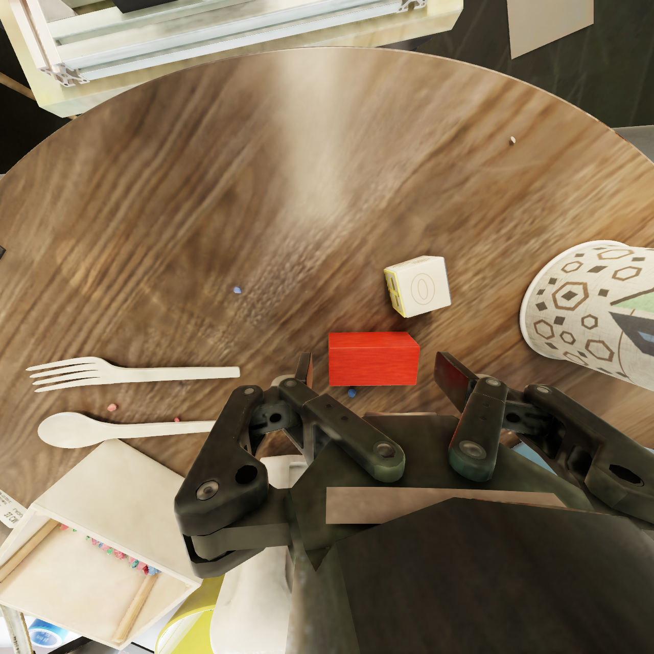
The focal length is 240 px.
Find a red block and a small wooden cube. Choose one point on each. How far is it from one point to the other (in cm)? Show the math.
Red block: pixel (345, 362), depth ≈ 15.9 cm
Small wooden cube: pixel (425, 282), depth ≈ 14.1 cm
Difference in the image plane ≈ 6.8 cm
Depth difference = 15.9 - 14.1 = 1.8 cm
Distance = √(difference in the image plane² + depth difference²) = √(6.8² + 1.8²) = 7.0 cm
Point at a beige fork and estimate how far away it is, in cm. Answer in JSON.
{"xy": [107, 374], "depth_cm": 19.2}
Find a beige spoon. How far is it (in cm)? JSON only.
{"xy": [84, 429], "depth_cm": 21.1}
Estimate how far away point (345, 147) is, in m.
0.146
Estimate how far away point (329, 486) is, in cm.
6.7
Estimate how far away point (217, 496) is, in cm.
6.2
